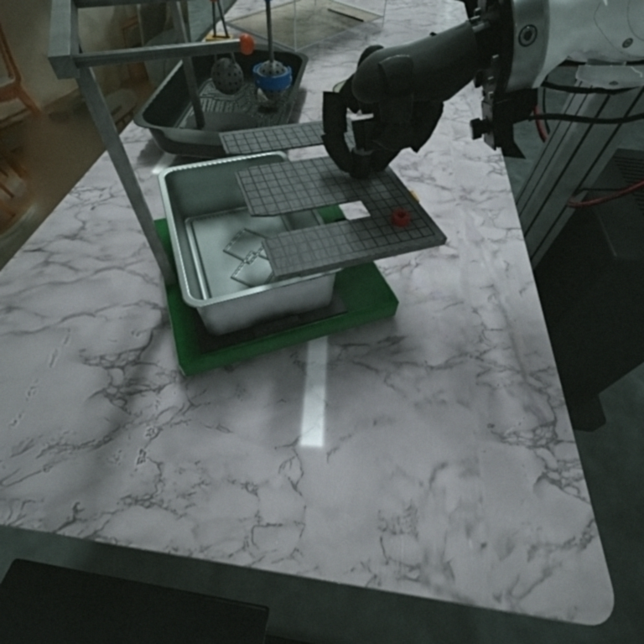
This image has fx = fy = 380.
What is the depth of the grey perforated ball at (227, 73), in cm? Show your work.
Actual size ~ 5.0 cm
Endpoints: (211, 73), (242, 73)
Size in pixels = 242 - 211 = 31 px
Distance = focal length * actual size / size in pixels = 380 * 5.0 / 31 = 61.3 cm
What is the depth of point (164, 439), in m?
0.376
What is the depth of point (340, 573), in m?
0.316
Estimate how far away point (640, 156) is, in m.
0.885
